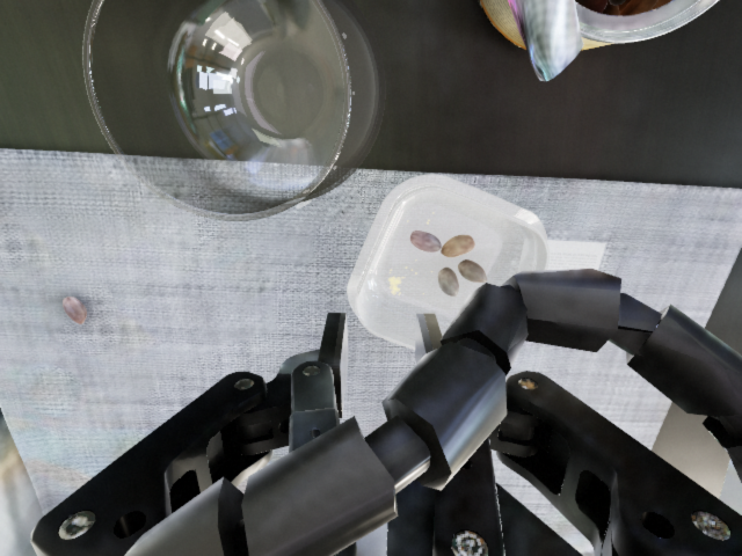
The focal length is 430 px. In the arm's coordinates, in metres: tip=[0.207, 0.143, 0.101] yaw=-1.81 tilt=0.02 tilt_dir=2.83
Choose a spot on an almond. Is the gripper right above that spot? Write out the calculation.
Almond: at (427, 243)
Going straight down, the gripper lands at: (378, 263)
Error right in the picture ≈ 0.025 m
Error up in the picture ≈ 0.014 m
Picture right, in the arm's axes = (cos(yaw), sin(yaw)) = (cos(-1.81), sin(-1.81)) = (-0.237, -0.972)
Picture up, in the arm's axes = (-sin(yaw), cos(yaw)) = (0.972, -0.237)
Move = error right · picture right + error up · picture up = 0.025 · (-0.237, -0.972) + 0.014 · (0.972, -0.237) = (0.008, -0.028) m
Target = tip + move = (0.207, 0.143) + (0.008, -0.028) = (0.215, 0.115) m
Length of the move = √(0.008² + (-0.028)²) = 0.029 m
Lined up (within 0.02 m)? 0.029 ≥ 0.02, so no
